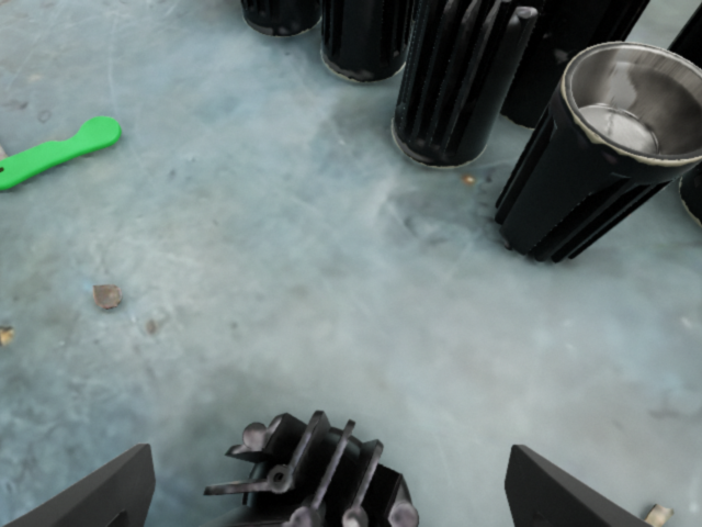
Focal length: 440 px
[request] How far is the spot at <171, 488> from where the picture was taken?
A. 15.2 centimeters
B. 32.0 centimeters
C. 46.4 centimeters
D. 22.1 centimeters
[reply] A.
[request] Give me the range from the camera to the spot at <454, 404>.
A. 9.4 centimeters
B. 30.4 centimeters
C. 16.9 centimeters
[reply] C.
[request] For this image, determine the depth of the spot at <363, 53>.
A. 22.3 centimeters
B. 13.9 centimeters
C. 57.0 centimeters
D. 35.7 centimeters
[reply] A.
